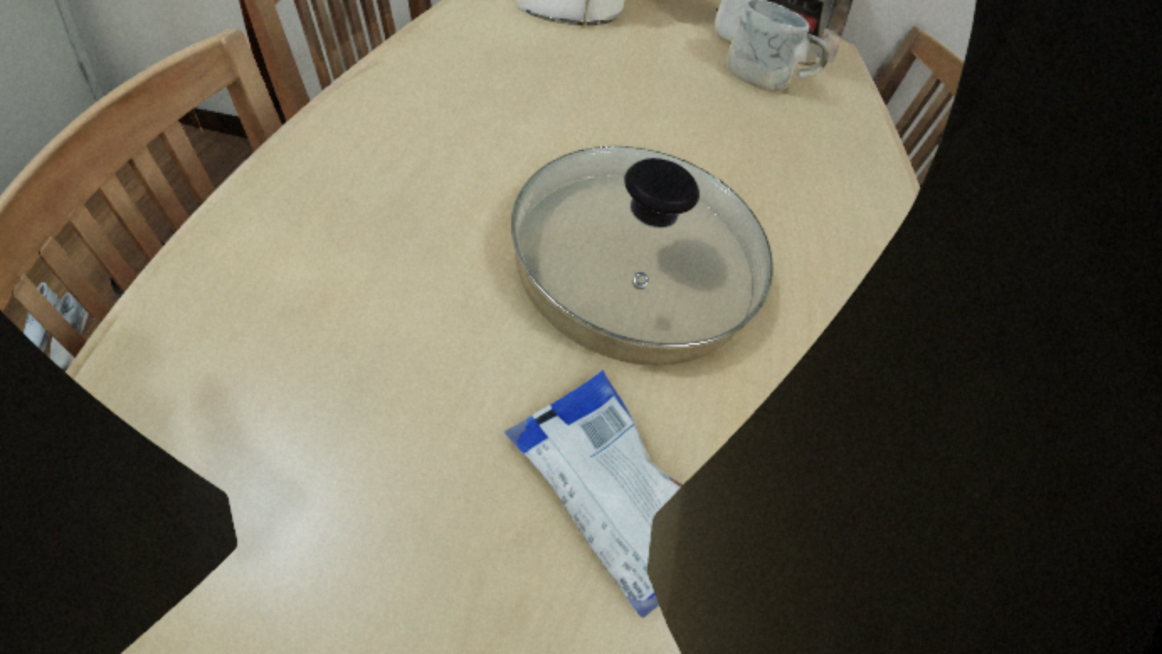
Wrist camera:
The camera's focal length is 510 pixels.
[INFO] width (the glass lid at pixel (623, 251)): 195 mm
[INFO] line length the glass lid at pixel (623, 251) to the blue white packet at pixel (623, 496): 158 mm
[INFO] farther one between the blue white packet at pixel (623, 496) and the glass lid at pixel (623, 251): The glass lid
